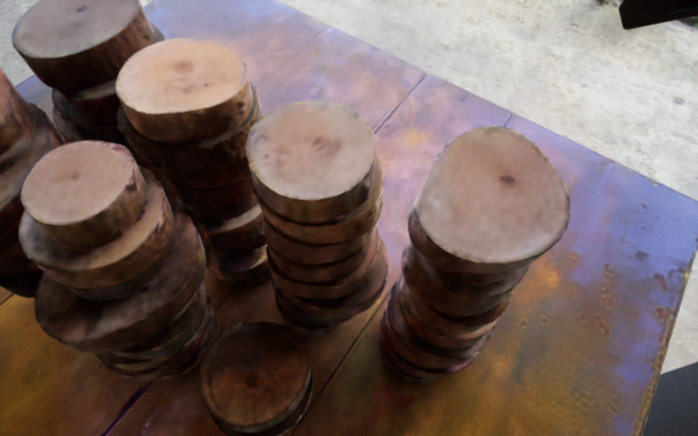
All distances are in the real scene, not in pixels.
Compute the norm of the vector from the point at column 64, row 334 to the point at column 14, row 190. approximately 0.078 m
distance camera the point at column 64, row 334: approximately 0.214 m
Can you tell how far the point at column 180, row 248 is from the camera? approximately 0.240 m
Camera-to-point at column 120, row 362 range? approximately 0.246 m
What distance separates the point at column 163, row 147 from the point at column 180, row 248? approximately 0.056 m
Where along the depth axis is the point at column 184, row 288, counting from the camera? approximately 0.231 m
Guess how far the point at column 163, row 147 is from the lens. approximately 0.218 m
